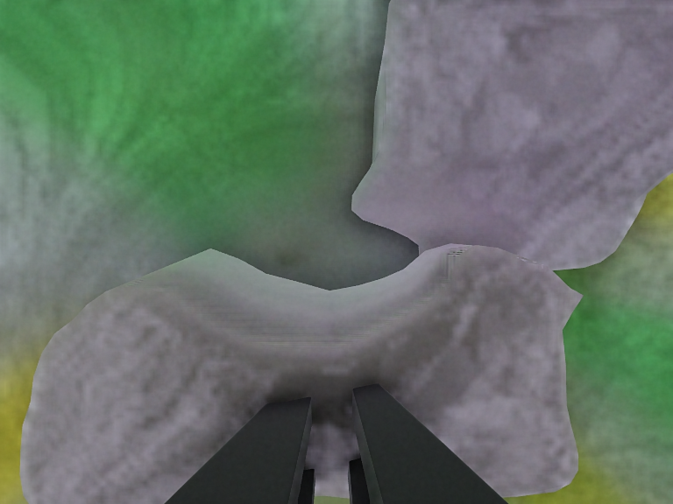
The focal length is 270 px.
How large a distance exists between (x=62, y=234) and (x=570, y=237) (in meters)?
0.20

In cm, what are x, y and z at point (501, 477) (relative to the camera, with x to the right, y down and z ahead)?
(6.2, 8.4, 10.1)

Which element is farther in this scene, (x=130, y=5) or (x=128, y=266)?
(x=128, y=266)

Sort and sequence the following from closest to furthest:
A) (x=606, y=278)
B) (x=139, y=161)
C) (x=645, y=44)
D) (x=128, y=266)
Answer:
(x=645, y=44), (x=139, y=161), (x=128, y=266), (x=606, y=278)

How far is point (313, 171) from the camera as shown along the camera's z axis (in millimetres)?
125

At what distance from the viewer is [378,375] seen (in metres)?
0.07

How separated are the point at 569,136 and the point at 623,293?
0.446 feet

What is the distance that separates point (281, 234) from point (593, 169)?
118 millimetres

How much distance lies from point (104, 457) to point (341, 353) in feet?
0.21

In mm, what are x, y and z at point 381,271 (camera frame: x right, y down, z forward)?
(25, 11, 147)

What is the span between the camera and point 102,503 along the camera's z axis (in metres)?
0.07

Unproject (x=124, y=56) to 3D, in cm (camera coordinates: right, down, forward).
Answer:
(-5.6, -5.2, 7.2)

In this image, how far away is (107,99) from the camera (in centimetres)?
8.0

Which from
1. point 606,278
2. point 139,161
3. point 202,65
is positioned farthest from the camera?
point 606,278

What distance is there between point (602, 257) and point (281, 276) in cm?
15.3

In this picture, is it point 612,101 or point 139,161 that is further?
point 139,161

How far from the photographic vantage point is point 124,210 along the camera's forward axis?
0.11 m

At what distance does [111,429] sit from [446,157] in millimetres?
121

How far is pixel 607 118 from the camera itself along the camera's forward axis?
0.234ft

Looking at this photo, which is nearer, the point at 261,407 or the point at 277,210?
the point at 261,407

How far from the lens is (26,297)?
112 mm

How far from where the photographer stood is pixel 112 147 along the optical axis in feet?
0.31

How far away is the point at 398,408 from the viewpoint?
2.48 inches
